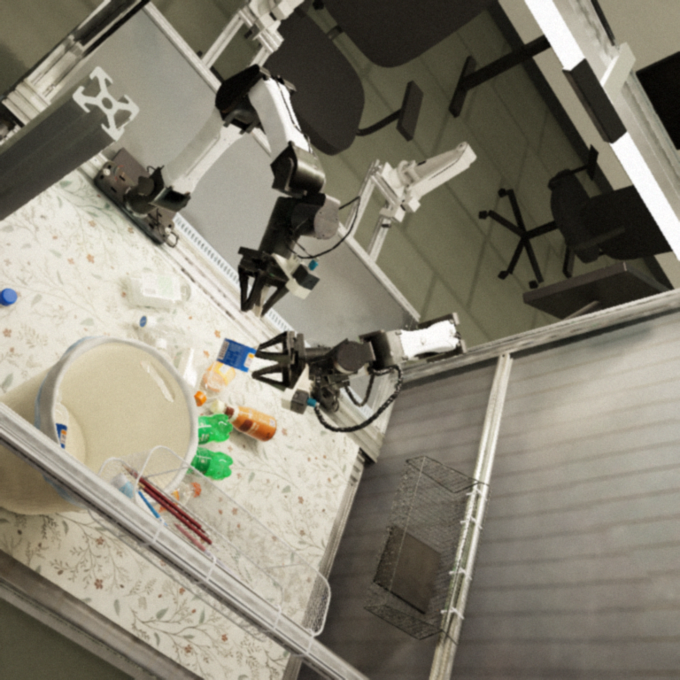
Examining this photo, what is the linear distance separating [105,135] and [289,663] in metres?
1.488

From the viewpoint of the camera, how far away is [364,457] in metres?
2.153

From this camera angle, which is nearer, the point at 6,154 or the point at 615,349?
the point at 6,154

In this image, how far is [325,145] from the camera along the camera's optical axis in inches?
112.45

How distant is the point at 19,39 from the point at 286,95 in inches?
59.45

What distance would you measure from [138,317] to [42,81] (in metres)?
0.523

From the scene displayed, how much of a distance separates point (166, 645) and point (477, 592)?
629 millimetres

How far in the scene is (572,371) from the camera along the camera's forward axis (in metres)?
1.900

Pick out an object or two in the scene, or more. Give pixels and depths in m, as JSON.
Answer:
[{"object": "clear plastic bottle", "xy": [175, 295], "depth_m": 1.713}, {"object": "white mesh basket", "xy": [144, 476], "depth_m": 1.177}, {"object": "green plastic bottle", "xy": [220, 431], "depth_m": 1.693}, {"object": "brown plastic bottle", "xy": [263, 427], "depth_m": 1.788}]

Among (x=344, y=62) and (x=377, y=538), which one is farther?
(x=344, y=62)

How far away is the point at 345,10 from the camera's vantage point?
2.884 m

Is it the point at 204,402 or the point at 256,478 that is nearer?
the point at 204,402

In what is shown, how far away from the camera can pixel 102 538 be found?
1489 mm

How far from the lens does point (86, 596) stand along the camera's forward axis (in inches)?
56.55

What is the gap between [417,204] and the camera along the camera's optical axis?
89.40 inches

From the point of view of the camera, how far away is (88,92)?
0.557 m

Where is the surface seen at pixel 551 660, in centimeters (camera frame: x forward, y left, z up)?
(143.6, -37.9, -57.6)

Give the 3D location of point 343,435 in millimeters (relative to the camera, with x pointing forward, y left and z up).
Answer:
(2076, -10, -247)
